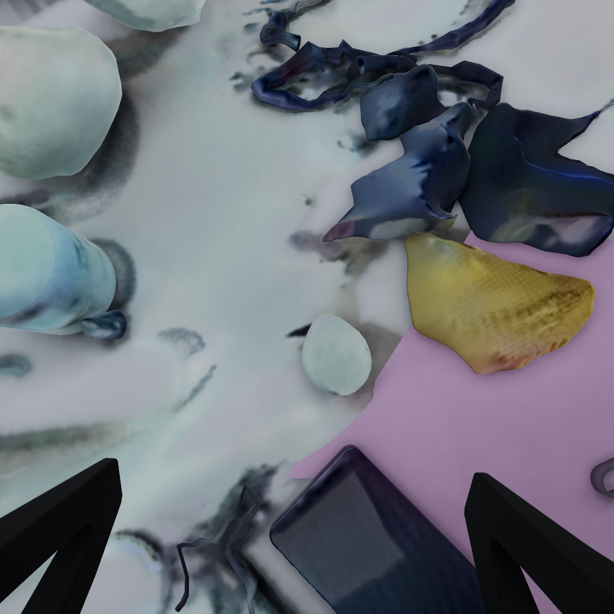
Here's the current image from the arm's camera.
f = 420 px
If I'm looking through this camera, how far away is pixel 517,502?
0.089 metres

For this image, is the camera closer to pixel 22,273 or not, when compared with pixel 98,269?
yep

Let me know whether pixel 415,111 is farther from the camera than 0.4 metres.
nope

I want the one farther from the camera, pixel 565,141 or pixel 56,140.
pixel 565,141

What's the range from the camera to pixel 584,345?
0.300 metres

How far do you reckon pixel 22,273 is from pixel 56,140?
0.092 metres

